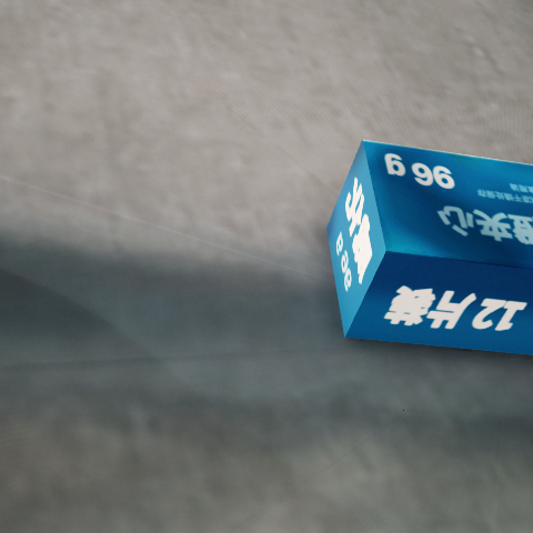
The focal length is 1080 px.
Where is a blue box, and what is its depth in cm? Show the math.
Pixel: (398, 205)
Edges: (476, 349), (494, 159)
Size in the image = √((494 - 476)² + (349 - 159)²) = 191 px
Physical size ≈ 6.8 cm
Depth = focal length × physical size / size in the image = 1080 × 6.8 / 191 = 38.5 cm
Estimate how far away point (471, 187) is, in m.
0.37
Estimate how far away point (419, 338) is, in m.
0.38
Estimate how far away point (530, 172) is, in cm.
38.9
